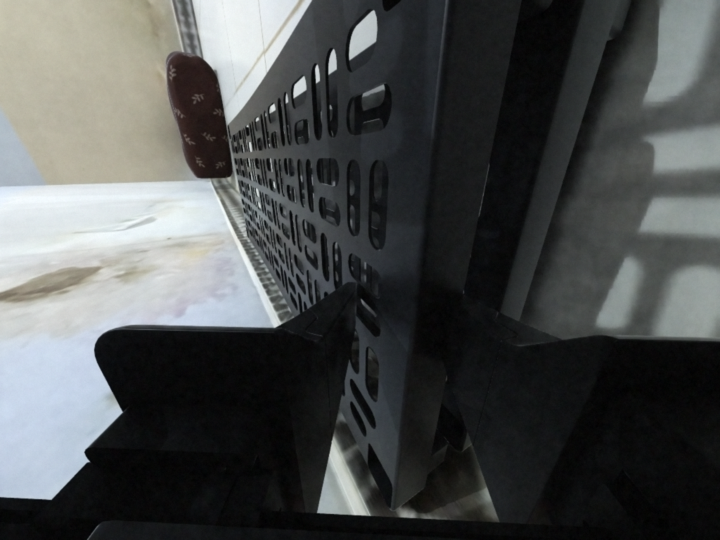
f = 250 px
Which one is less deep in the scene, the point at <39, 399> or the brown patterned pillow located at <199, 142>? Answer in a sentence.
The point at <39, 399> is closer to the camera.

Which has the larger depth value, the point at <181, 102> or the black perforated rack located at <432, 46>? Answer in a sentence.
It's the point at <181, 102>.

The point at <302, 98> and the point at <438, 458>: which is further from the camera? Answer in a sentence.
The point at <302, 98> is the farther one.

What distance is the point at <518, 272> from the camera at? Tell me briefly.
Approximately 101 millimeters.

How far is the point at <557, 503> from me, looking through this camera? Answer in a sentence.
It's about 47 millimeters away.

What depth does the camera see the point at <639, 277> at? Tell me briefly.
Maybe 95 millimeters.

In the actual world, the brown patterned pillow located at <199, 142> is how far from the point at <438, 458>? Tell me briefly.
Approximately 1412 millimeters.

